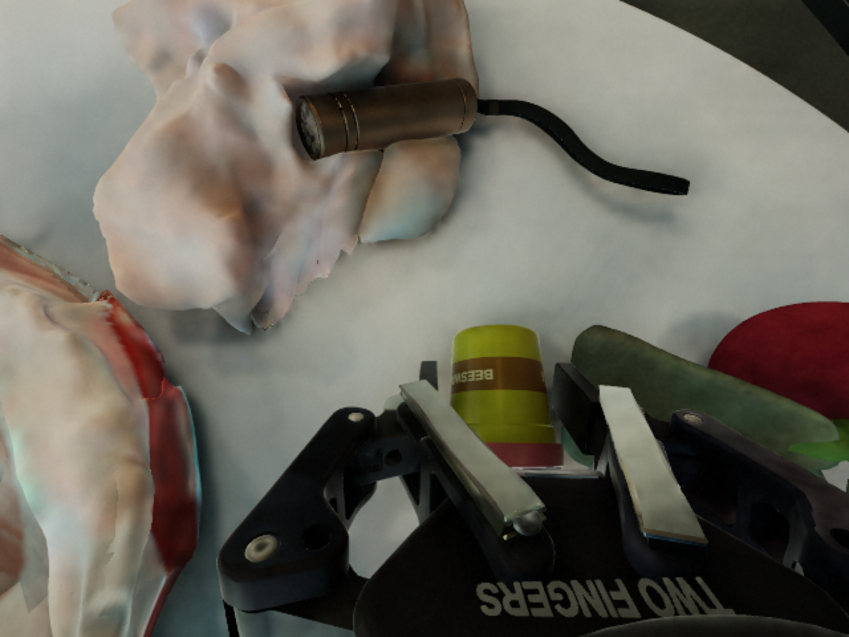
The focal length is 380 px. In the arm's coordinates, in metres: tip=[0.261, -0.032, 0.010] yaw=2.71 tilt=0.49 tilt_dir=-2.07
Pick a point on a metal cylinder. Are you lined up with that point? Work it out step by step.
Metal cylinder: at (391, 124)
Spot straight below the gripper: (486, 379)
Gap right in the picture ≈ -0.046 m
Gap up in the picture ≈ 0.112 m
Picture right, in the arm's axes = (cos(yaw), sin(yaw)) = (cos(2.71), sin(2.71)) = (-0.908, 0.418)
Picture up, in the arm's axes = (-sin(yaw), cos(yaw)) = (-0.418, -0.908)
Move = gap right · picture right + gap up · picture up = -0.046 · (-0.908, 0.418) + 0.112 · (-0.418, -0.908) = (-0.005, -0.121) m
Target = tip + move = (0.261, -0.032) + (-0.005, -0.121) = (0.256, -0.153) m
Length of the move = √((-0.005)² + (-0.121)²) = 0.121 m
Lined up (within 0.02 m)? 0.121 ≥ 0.02, so no
